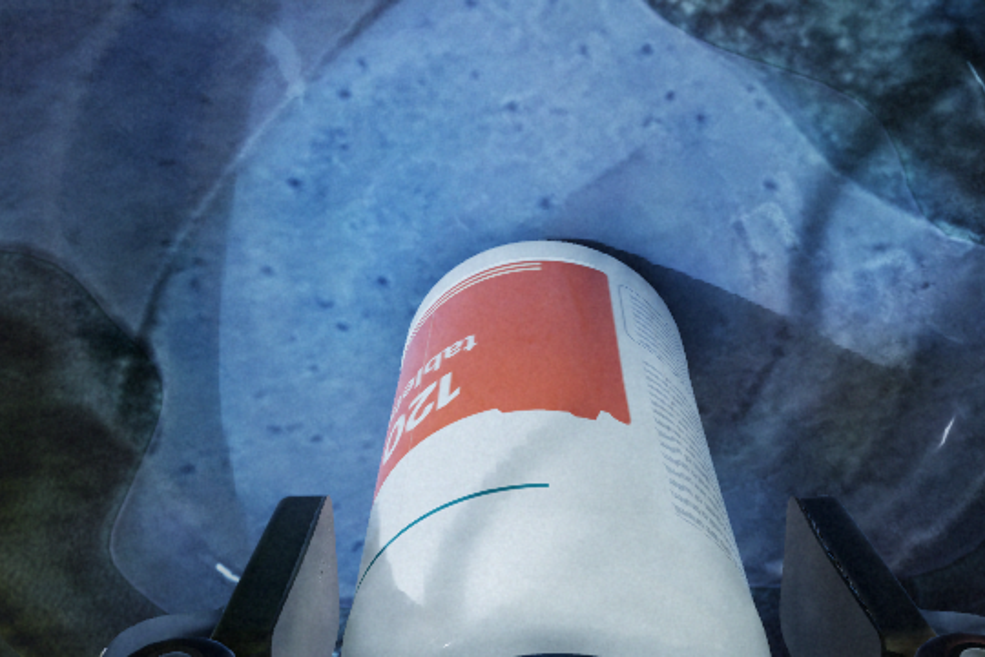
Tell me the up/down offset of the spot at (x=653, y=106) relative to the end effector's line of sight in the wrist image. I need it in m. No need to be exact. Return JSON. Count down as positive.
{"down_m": -0.06}
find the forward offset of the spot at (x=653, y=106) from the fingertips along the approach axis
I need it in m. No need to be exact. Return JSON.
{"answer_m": 0.03}
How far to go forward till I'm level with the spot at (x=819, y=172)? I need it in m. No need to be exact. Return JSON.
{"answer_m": 0.03}
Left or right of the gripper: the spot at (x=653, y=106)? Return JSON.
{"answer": "right"}
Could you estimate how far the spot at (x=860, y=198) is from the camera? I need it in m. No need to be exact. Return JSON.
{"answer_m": 0.16}
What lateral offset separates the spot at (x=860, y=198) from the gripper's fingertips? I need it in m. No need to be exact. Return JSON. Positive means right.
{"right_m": 0.05}
